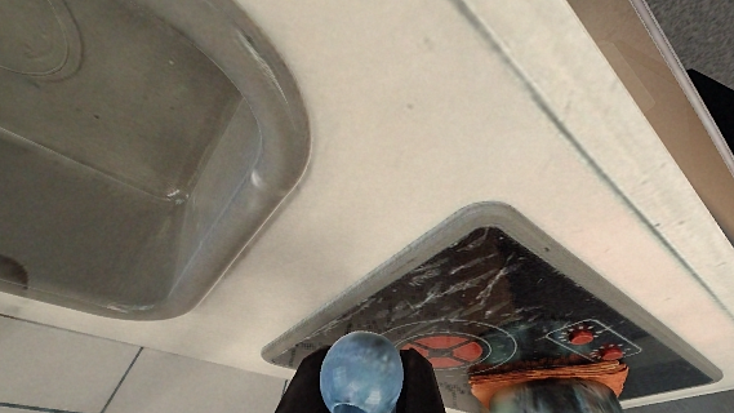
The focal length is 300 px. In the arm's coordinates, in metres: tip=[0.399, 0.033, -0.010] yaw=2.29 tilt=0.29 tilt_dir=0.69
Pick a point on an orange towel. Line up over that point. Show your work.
Orange towel: at (615, 372)
Going straight down, the gripper lands at: (377, 282)
Gap right in the image ≈ 0.146 m
Gap up in the image ≈ -0.097 m
Image right, in the arm's axes = (cos(yaw), sin(yaw)) = (cos(2.29), sin(2.29)) = (-0.659, 0.752)
Image up, in the arm's axes = (-sin(yaw), cos(yaw)) = (-0.752, -0.659)
Move = gap right * image right + gap up * image up = 0.146 * (-0.659, 0.752) + (-0.097) * (-0.752, -0.659) = (-0.023, 0.174) m
New position = tip + move = (0.399, 0.033) + (-0.023, 0.174) = (0.376, 0.207) m
Length of the move = sqrt((-0.023)^2 + 0.174^2) = 0.176 m
Lined up to begin with (within 0.02 m)? 0.176 >= 0.02, so no
